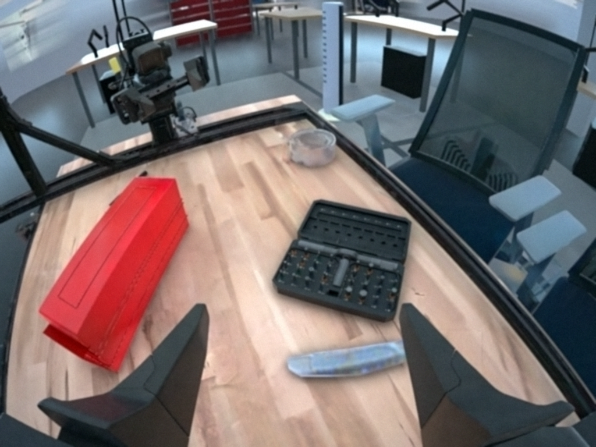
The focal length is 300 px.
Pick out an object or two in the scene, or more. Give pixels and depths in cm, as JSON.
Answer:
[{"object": "clear round cylinder", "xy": [309, 142], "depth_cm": 64.6}, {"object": "red box", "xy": [84, 297], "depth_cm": 27.2}]

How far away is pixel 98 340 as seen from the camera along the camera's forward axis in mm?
274

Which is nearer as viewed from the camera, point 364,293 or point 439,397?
point 439,397

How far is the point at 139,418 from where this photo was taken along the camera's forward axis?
0.06m

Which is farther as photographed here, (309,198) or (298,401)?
(309,198)

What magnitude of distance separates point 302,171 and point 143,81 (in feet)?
1.14

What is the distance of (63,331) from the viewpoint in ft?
0.85

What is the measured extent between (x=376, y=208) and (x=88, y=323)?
452 mm

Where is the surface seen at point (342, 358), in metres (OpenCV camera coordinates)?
(0.048, 0.147, 0.307)

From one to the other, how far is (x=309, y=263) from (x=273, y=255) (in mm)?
62

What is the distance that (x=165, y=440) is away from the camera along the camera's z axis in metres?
0.07

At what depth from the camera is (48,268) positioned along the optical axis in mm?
433

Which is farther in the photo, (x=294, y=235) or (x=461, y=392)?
(x=294, y=235)

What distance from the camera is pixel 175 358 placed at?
0.293ft

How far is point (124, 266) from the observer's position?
1.060 feet

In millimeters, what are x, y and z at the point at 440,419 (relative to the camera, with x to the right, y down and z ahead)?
(44, 61, 74)

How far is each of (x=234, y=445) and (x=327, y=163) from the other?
51.5 centimetres

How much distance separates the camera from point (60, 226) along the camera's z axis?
51.6cm
